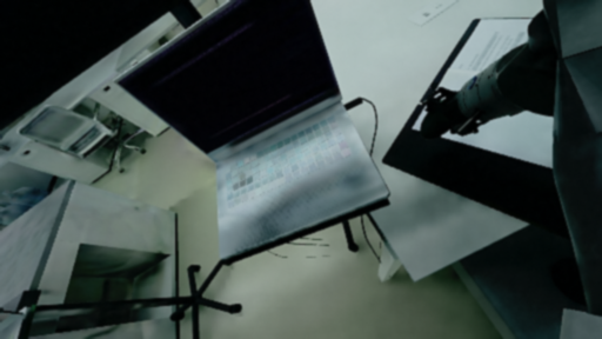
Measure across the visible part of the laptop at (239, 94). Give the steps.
Real size ≈ 37.6 cm
Edges: (200, 20), (309, 226)
Size in pixels = √((309 − 200)² + (226 − 20)²) = 233 px
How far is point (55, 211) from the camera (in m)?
1.125
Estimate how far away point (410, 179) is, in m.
0.459
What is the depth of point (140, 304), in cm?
97.0
